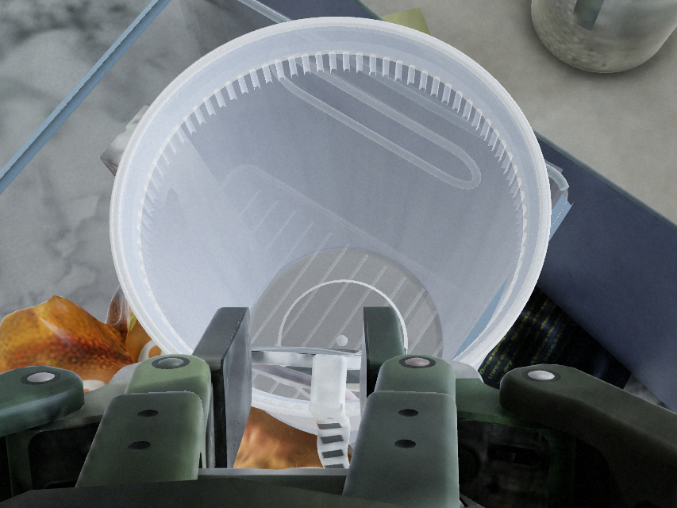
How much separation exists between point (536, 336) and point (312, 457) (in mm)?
114

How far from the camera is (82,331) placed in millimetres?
298

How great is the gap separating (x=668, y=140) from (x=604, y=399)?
31.2 centimetres

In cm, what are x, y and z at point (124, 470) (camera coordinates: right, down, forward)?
(-2.2, 2.3, 9.2)

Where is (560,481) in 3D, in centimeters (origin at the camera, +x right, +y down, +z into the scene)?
(3.3, 3.4, 12.8)

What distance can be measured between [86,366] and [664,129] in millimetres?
277

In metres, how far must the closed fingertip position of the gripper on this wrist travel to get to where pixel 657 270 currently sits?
0.149

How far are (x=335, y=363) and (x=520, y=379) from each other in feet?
0.275

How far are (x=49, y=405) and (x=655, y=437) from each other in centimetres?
8.2

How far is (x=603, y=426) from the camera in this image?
0.113 meters

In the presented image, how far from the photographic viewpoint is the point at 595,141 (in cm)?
40.1

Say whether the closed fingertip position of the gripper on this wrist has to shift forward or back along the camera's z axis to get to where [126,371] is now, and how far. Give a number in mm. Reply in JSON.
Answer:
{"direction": "back", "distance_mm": 34}

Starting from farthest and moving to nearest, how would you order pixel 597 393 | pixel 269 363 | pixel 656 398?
pixel 656 398
pixel 269 363
pixel 597 393

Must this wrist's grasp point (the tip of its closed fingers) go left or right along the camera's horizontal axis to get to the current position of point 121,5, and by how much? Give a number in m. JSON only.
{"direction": "left", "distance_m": 0.104}

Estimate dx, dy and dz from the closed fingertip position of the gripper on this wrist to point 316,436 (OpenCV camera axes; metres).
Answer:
(-0.002, 0.044, 0.131)

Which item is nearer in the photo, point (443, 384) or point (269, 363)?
point (443, 384)

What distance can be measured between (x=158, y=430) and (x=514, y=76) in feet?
1.139

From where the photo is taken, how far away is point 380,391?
4.46 inches

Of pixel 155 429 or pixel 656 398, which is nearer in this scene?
pixel 155 429

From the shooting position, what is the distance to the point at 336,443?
23.5 cm

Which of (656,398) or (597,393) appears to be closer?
(597,393)

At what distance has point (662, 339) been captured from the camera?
315 millimetres

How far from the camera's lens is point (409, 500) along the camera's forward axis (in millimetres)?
85

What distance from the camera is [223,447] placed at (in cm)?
14.7

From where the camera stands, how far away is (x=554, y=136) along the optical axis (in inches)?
15.85

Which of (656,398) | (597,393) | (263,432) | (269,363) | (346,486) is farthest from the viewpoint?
(656,398)

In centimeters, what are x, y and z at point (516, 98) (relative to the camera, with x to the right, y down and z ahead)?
(8.4, -7.4, 41.1)
